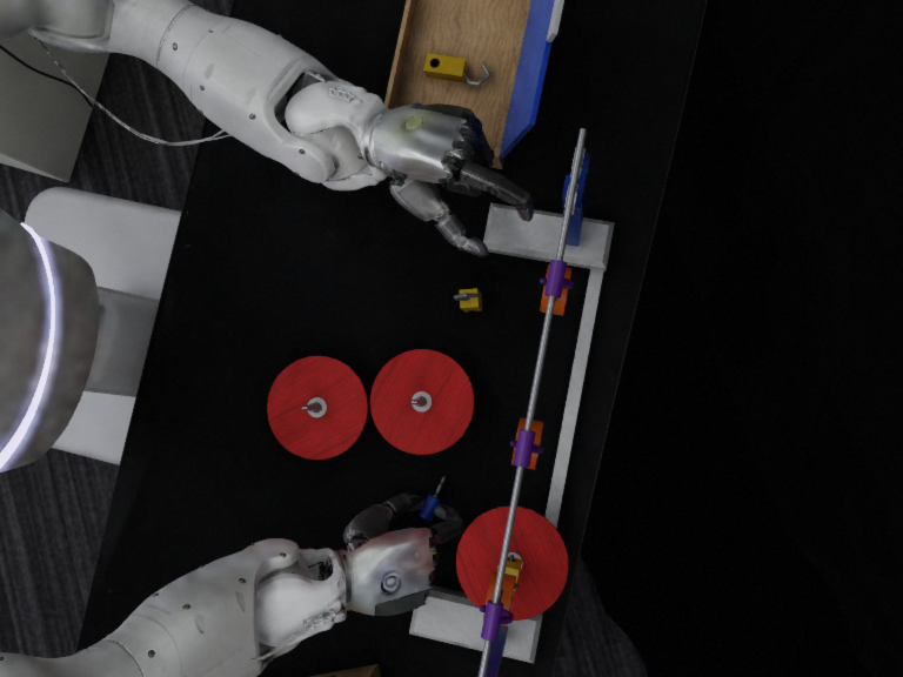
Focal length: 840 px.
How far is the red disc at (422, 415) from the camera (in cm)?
99.2
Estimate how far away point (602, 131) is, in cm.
102.7
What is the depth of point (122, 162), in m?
1.92
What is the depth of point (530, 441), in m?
0.70
